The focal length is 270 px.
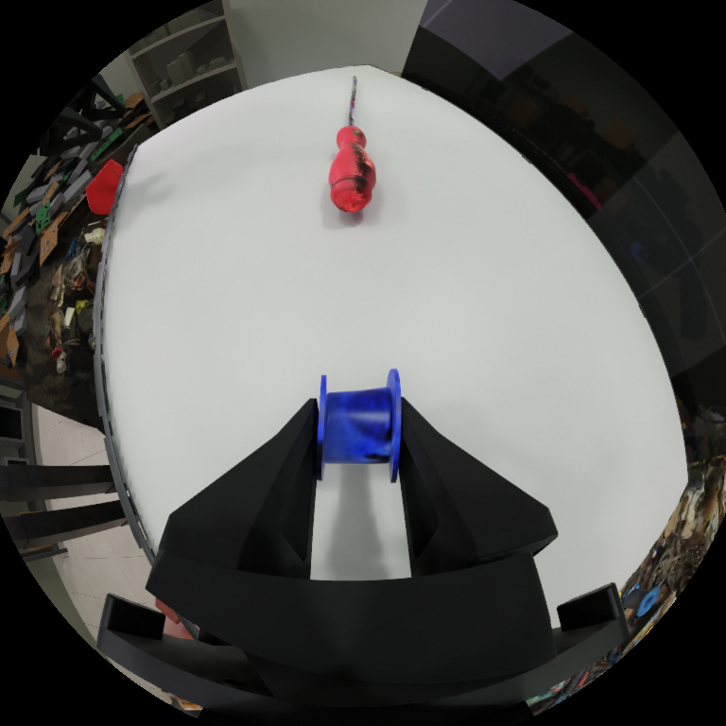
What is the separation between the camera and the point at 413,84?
0.289 metres

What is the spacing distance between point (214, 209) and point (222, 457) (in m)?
0.215

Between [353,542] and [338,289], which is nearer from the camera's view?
[353,542]

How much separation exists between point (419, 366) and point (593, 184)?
37.1cm

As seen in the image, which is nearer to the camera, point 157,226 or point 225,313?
point 225,313

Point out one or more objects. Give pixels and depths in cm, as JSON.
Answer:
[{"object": "long red screwdriver", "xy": [355, 192], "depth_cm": 16.1}, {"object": "long grey edge strip", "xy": [126, 508], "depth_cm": 12.3}, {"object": "blue spool", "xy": [369, 432], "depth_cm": 9.5}]

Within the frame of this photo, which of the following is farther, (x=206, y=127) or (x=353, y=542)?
(x=206, y=127)

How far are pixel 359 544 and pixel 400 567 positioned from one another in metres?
0.030

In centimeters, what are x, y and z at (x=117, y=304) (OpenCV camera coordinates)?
(-22.6, -5.4, 17.3)

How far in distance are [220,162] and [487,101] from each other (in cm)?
42.3

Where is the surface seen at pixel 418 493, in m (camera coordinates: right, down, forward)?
(0.020, 0.047, 0.089)

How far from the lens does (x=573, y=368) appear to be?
0.535 ft

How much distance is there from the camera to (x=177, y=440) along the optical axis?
146mm

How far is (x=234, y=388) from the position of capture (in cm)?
15.6

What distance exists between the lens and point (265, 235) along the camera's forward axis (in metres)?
0.187

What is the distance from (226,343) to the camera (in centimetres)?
16.4

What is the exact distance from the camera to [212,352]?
16.2cm

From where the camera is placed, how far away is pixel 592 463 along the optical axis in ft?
0.473
